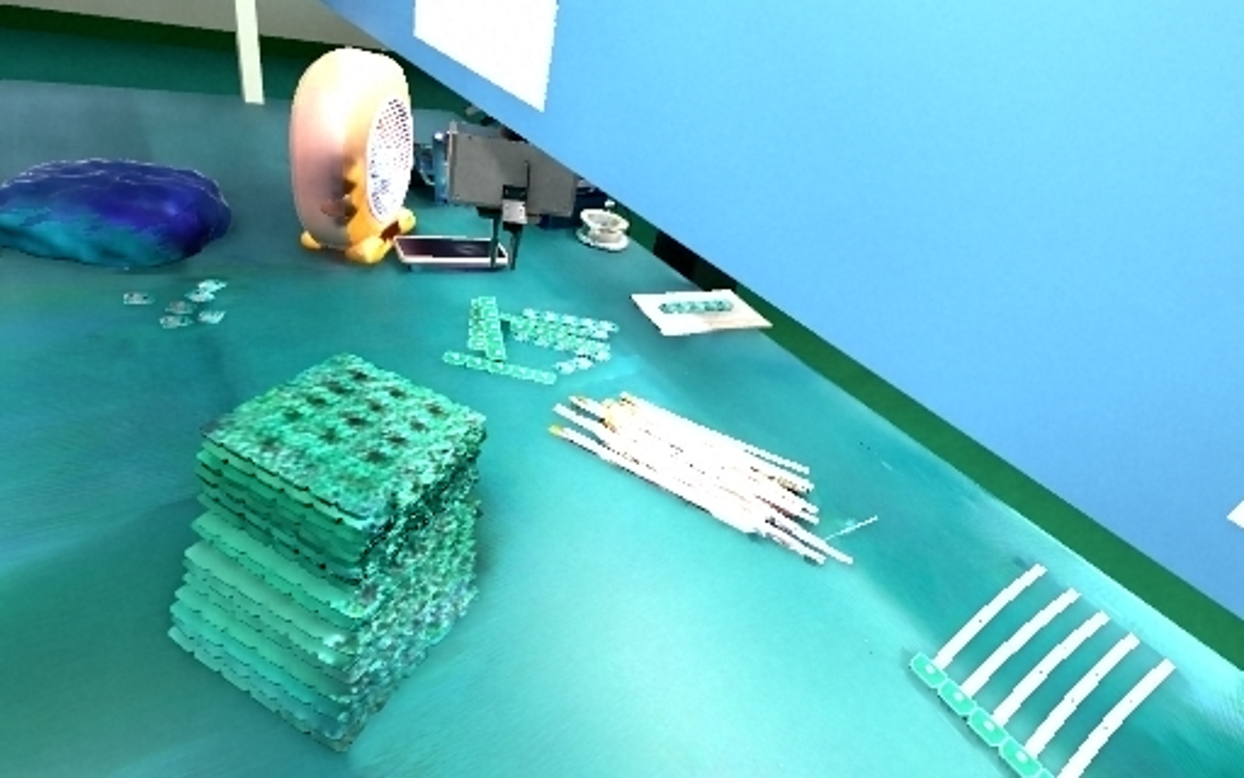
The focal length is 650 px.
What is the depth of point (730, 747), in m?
0.488
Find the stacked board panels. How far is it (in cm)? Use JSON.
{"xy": [324, 448], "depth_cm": 51.4}
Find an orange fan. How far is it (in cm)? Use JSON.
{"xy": [331, 149], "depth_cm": 86.2}
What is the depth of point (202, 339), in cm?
76.6
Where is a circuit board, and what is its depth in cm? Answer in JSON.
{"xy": [1016, 754], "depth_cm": 52.8}
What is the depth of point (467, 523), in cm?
57.5
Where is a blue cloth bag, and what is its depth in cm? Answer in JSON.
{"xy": [190, 205], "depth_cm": 91.8}
